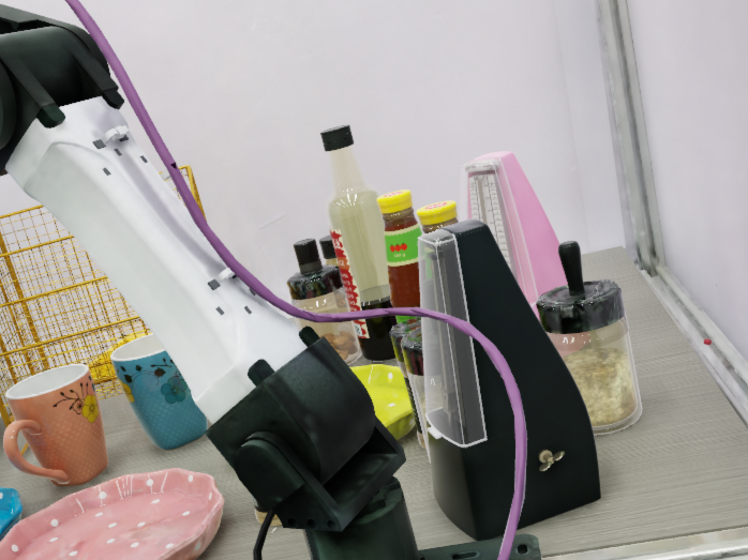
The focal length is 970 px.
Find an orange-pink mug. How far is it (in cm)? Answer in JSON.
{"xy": [69, 414], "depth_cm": 91.2}
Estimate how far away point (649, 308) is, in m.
0.99
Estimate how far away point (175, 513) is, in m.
0.80
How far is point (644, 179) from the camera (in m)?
1.22
